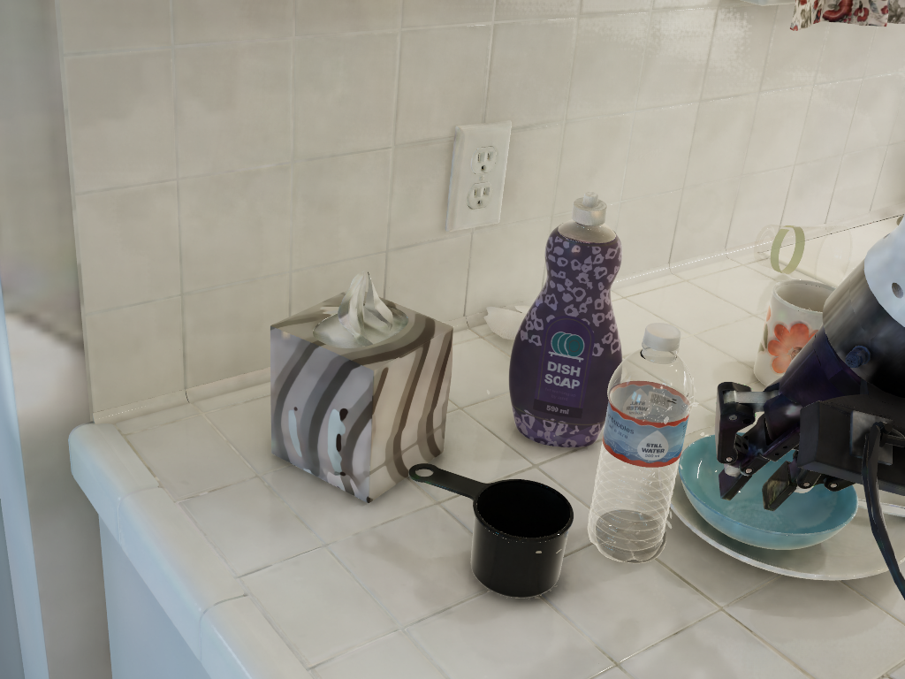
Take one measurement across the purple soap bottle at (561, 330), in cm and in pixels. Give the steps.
True size: about 9.2 cm
Opposite edges: (523, 320), (621, 347)
Size in pixels = sqrt((621 - 523)^2 + (347 - 320)^2) = 102 px
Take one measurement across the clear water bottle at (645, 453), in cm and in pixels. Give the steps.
True size: about 6.0 cm
Opposite edges: (601, 445), (678, 460)
Size in pixels = sqrt((678 - 601)^2 + (460 - 445)^2) = 78 px
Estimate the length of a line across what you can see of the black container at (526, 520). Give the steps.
True size: about 7.5 cm
Opposite edges: (477, 578), (493, 482)
Size in pixels = sqrt((493 - 477)^2 + (578 - 482)^2) = 97 px
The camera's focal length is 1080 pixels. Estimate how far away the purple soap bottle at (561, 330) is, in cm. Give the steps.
Distance = focal length * true size / size in pixels = 1080 * 9.2 / 102 = 97.4 cm
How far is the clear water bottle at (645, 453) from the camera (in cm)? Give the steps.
Distance = focal length * true size / size in pixels = 1080 * 6.0 / 78 = 83.1 cm
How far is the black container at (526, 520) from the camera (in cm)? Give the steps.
Distance = focal length * true size / size in pixels = 1080 * 7.5 / 97 = 83.5 cm
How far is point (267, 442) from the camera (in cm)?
98.5
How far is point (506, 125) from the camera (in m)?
1.127
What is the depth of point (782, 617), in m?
0.832
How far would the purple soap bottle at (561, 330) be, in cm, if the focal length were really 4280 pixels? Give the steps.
Distance = focal length * true size / size in pixels = 4280 * 9.2 / 102 = 386.0 cm
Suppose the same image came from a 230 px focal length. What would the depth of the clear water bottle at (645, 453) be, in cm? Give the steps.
Distance = focal length * true size / size in pixels = 230 * 6.0 / 78 = 17.7 cm
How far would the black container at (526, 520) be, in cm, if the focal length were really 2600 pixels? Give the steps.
Distance = focal length * true size / size in pixels = 2600 * 7.5 / 97 = 201.0 cm
